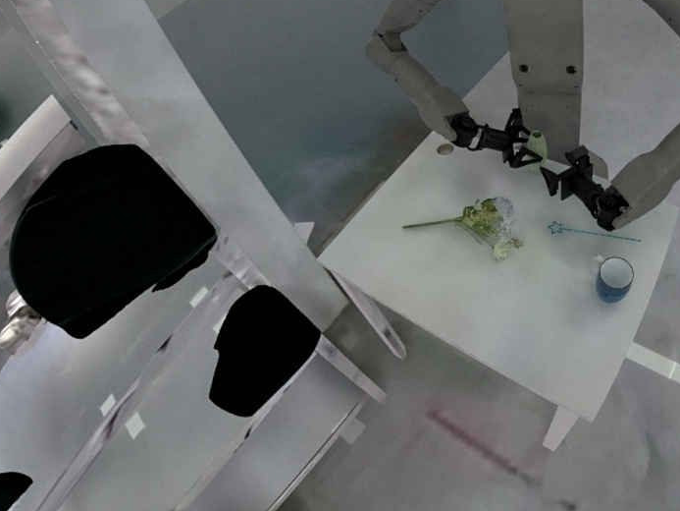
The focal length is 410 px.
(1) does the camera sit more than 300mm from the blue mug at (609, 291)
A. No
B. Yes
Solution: B
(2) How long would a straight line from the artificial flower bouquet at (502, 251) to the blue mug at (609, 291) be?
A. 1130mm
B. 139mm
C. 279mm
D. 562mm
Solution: C
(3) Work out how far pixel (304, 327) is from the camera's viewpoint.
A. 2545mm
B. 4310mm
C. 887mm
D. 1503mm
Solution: C
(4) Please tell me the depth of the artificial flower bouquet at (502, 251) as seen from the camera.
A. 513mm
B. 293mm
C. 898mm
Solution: C
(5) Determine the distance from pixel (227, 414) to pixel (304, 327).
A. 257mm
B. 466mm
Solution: B
